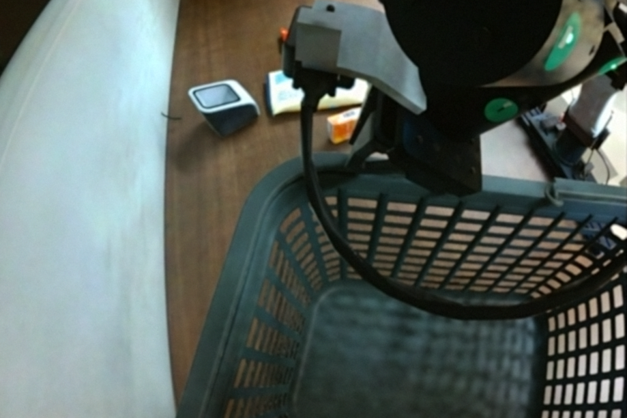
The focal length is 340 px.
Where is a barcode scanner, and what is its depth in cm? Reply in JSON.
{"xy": [223, 100], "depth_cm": 69.1}
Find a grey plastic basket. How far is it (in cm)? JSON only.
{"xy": [433, 380], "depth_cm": 35.6}
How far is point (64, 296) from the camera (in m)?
0.277
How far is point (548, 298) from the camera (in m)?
0.076
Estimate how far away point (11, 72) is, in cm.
29.3
